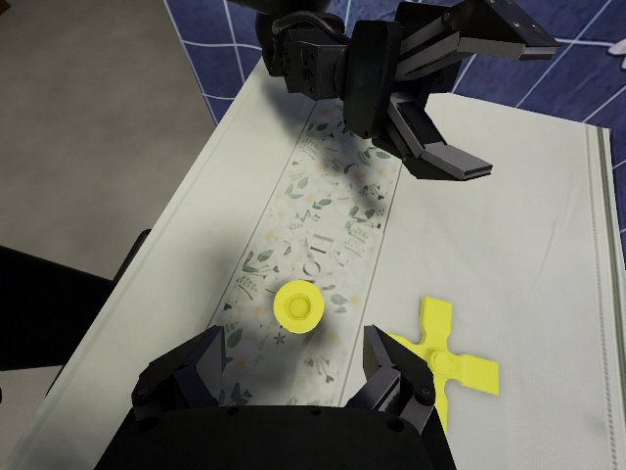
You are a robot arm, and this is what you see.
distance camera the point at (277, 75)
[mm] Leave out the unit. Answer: 333
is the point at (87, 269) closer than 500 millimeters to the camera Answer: Nope
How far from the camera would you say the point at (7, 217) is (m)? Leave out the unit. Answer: 1.12
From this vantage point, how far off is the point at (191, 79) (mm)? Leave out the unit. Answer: 1483
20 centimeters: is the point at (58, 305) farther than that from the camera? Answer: Yep
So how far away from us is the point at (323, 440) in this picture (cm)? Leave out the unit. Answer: 7
